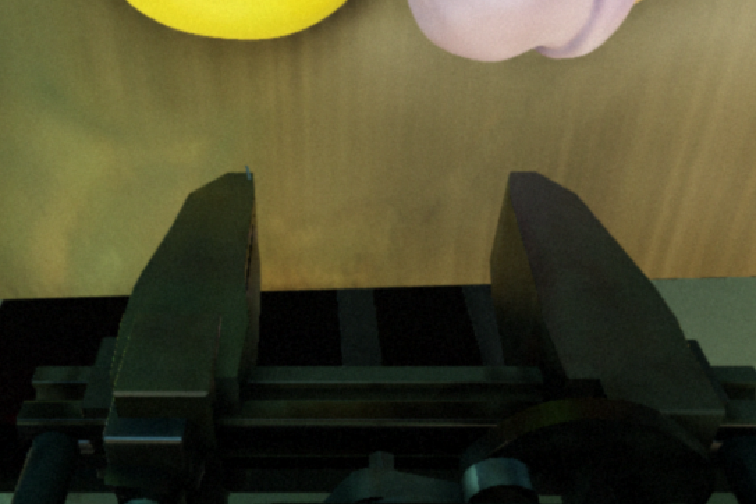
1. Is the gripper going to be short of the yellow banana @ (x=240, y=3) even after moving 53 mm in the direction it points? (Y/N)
N.
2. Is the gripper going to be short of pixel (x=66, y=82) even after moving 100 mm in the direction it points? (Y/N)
N.
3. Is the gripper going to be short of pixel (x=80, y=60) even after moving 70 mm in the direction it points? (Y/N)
N.
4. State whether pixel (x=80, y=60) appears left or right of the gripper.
Left.
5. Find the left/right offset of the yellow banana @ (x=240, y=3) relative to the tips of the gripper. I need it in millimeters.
Left by 27 mm.
